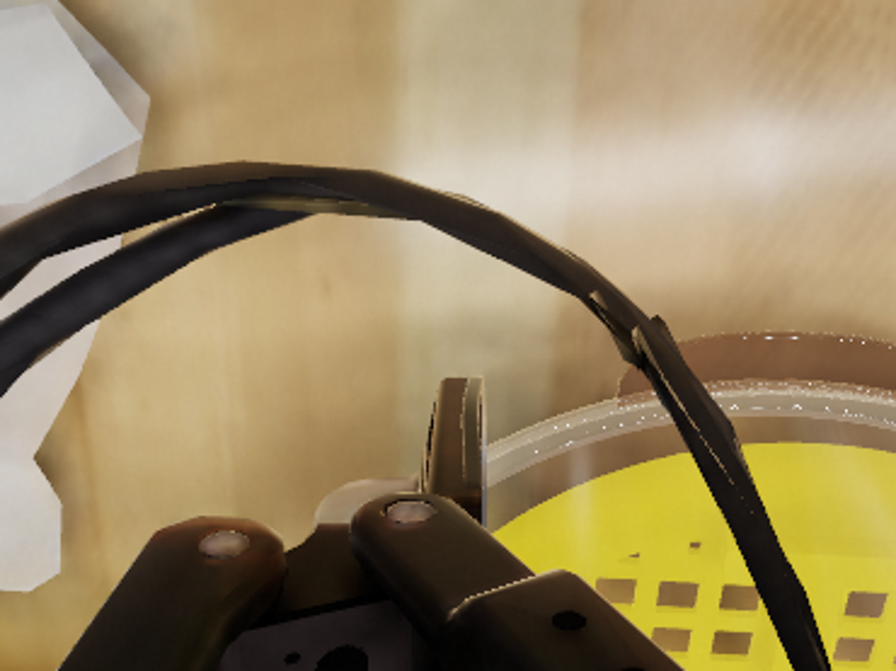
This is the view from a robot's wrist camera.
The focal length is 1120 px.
From the end effector fingertips to pixel column 759, row 168 it is 3.9 cm.
From the end effector fingertips to pixel column 78, row 265 it is 10.1 cm.
From the end effector fingertips to pixel column 313, row 236 it is 6.9 cm.
